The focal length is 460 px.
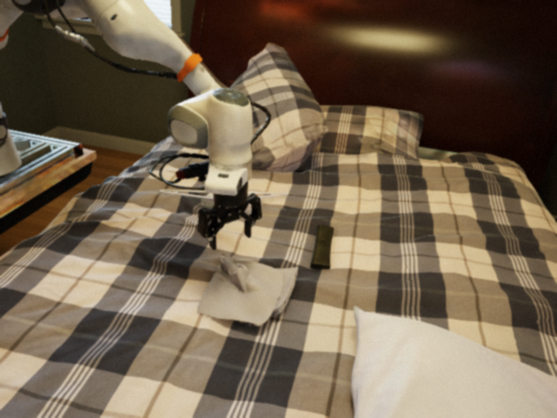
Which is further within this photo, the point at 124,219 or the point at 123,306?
the point at 124,219

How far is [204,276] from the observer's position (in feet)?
3.737

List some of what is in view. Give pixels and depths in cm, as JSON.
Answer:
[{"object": "crumpled grey cloth", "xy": [245, 287], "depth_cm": 104.3}, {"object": "long black case", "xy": [325, 244], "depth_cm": 127.7}]

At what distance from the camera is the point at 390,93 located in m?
2.135

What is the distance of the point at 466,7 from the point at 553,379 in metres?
1.727

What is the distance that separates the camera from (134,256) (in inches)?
46.24

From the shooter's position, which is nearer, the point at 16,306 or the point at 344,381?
the point at 344,381

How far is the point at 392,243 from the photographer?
4.292 ft

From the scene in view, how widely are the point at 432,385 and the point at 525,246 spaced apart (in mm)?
745

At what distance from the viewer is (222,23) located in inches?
88.31

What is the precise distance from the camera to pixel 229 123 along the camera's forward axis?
0.857 metres

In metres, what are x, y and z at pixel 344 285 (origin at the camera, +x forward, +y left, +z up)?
(1.120, -0.161, -0.186)

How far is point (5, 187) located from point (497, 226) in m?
1.386

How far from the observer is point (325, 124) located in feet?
5.104

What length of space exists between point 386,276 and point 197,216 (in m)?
0.581

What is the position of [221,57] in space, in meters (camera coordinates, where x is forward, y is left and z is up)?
(2.274, 0.283, 0.754)

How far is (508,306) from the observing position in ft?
3.440

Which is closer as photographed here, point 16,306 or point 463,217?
point 16,306
